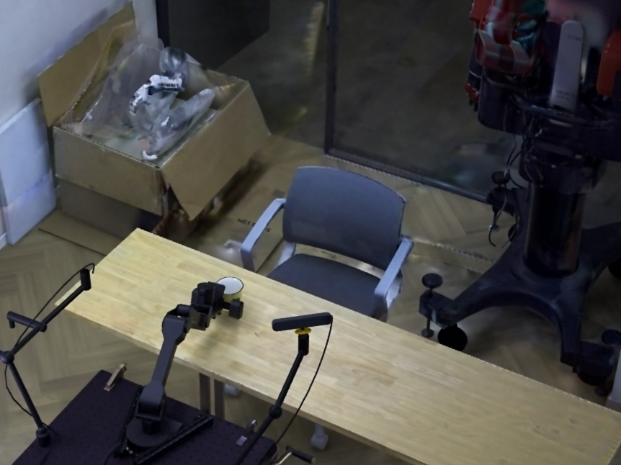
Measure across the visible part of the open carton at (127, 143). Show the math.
True span ≈ 92.8 cm
Edge pixels: (75, 219), (189, 54)
Span in pixels = √((189 − 75)² + (219 − 54)²) = 201 px
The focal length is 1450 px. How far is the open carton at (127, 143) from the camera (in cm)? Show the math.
Distance = focal length × true span / span in pixels = 1450 × 92.8 / 201 = 669.5 cm
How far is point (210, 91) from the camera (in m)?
6.555
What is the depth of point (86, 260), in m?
6.426
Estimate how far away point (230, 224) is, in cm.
654.5
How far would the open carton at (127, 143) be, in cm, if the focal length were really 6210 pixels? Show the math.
Distance = focal length × true span / span in pixels = 6210 × 92.8 / 201 = 2867.1 cm
